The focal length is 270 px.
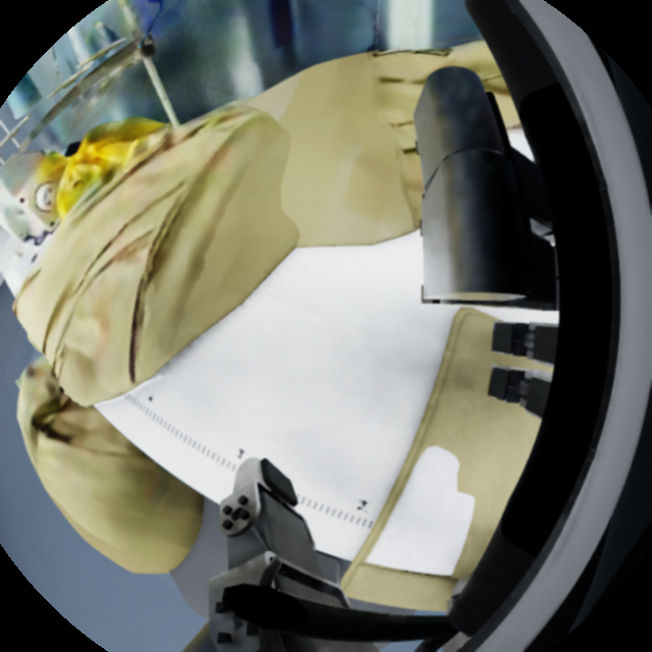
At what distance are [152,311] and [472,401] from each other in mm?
285

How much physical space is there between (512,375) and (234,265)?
9.61 inches

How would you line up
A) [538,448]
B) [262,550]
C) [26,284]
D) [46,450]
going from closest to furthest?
[538,448] → [262,550] → [26,284] → [46,450]

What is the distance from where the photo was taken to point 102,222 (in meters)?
0.243

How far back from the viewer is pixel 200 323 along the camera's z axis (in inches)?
8.64

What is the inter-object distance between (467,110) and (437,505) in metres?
0.216

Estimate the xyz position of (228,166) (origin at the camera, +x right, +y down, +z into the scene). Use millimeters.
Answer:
(-110, -180, 254)

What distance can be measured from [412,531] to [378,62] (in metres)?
0.496

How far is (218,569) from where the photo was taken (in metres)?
0.369

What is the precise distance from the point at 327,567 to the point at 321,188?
0.556m

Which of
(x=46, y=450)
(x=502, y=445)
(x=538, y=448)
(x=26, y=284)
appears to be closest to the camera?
(x=538, y=448)

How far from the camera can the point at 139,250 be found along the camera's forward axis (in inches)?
8.93

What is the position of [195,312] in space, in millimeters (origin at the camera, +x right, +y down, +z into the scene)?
(-116, -12, 220)

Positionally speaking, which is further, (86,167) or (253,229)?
(86,167)

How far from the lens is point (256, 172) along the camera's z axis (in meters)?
0.260

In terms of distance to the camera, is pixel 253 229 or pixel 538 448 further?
pixel 253 229

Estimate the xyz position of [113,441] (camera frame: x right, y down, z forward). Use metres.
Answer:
(-0.407, 0.222, 0.372)

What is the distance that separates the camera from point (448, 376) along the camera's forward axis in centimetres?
19.4

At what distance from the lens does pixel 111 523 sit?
0.308 meters

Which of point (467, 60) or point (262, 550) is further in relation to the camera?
point (467, 60)

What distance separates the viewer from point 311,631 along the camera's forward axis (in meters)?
0.008

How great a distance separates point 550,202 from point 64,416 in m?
0.690

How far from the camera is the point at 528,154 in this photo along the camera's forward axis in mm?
238
